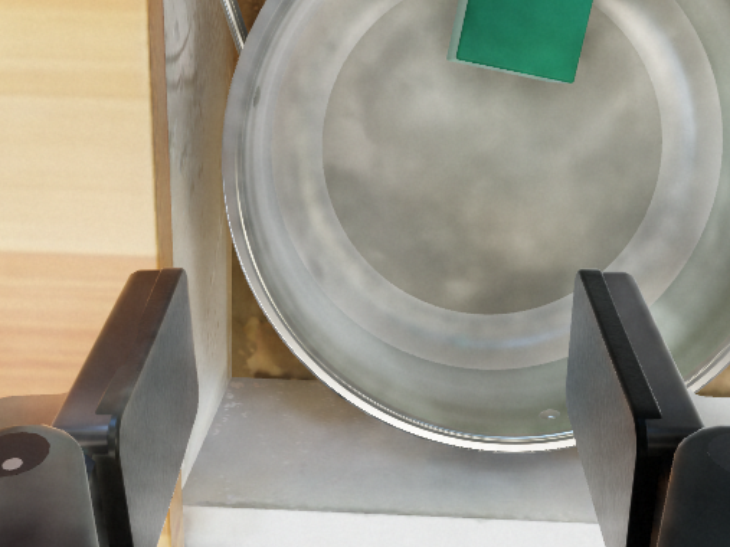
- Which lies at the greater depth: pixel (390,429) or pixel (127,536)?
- pixel (390,429)
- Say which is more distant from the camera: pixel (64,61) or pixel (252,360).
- pixel (252,360)
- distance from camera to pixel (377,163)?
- 27.5 cm
